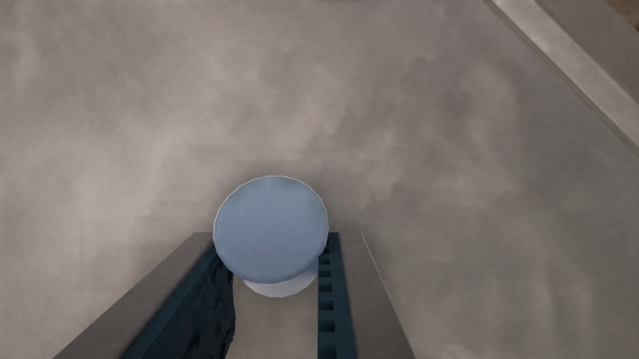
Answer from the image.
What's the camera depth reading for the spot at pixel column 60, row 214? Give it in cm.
approx. 9.8 cm
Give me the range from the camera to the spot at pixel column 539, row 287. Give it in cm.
approx. 9.5 cm
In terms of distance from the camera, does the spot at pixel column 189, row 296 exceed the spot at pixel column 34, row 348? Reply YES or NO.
NO
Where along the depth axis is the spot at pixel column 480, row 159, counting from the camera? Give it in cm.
approx. 9.7 cm
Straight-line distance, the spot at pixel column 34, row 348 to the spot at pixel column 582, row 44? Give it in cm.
approx. 19.0 cm
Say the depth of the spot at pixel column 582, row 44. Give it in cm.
approx. 9.5 cm
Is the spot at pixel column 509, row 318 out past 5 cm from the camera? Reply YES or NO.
YES
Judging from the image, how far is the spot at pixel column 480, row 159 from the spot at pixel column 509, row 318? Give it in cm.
approx. 4.8 cm
